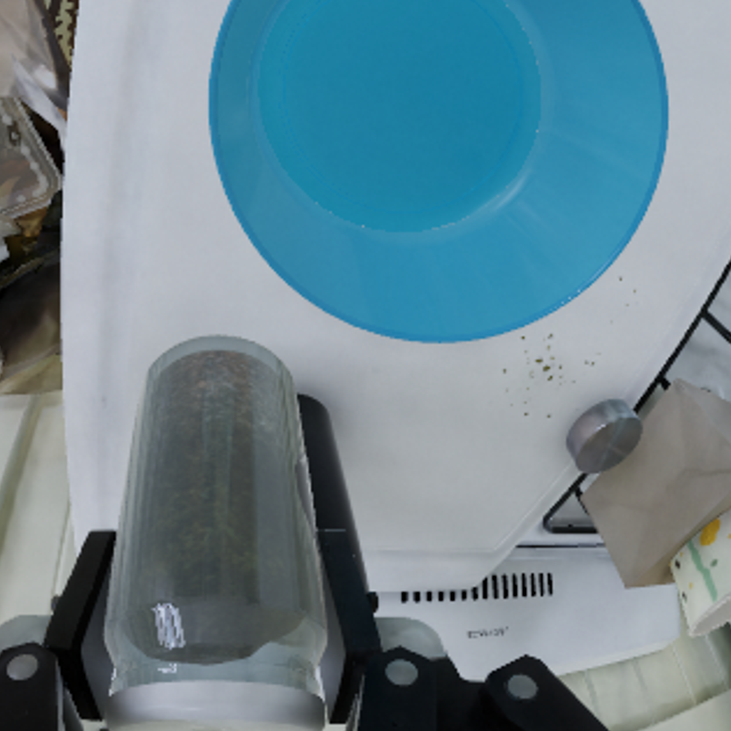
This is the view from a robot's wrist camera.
Q1. Estimate the distance between the camera and the blue bowl at (300, 89). Use cm. Roughly is fine. Reply in plain English.
A1. 14 cm, roughly.

Q2. Could you check which is nearer to the camera, the brown container at (699, 449) or the grey bottle at (258, 583)? Reply in plain English.
A2. Should be the grey bottle.

Q3. Work out how far the surface at (19, 502) is from the camera's viewpoint. Use cm. Roughly is fine. Reply in plain English.
A3. I'd say 38 cm.

Q4. What is the depth value of the surface at (509, 397) (cm)? Roughly is fine. Reply in plain English.
A4. Maybe 24 cm.

Q5. What's the distance to the surface at (351, 588) from the camera position (cm)? Roughly is fine. Reply in plain English.
A5. That's 9 cm.

Q6. Depth estimate for the surface at (133, 272), please. Use cm. Roughly is fine. Reply in plain English.
A6. Somewhere near 16 cm.

Q7. Let me know the depth of the surface at (19, 82). Use cm. Roughly is fine. Reply in plain English.
A7. 20 cm or so.

Q8. Say the depth of the surface at (63, 578). Use cm. Roughly is fine. Reply in plain English.
A8. Depth: 34 cm.

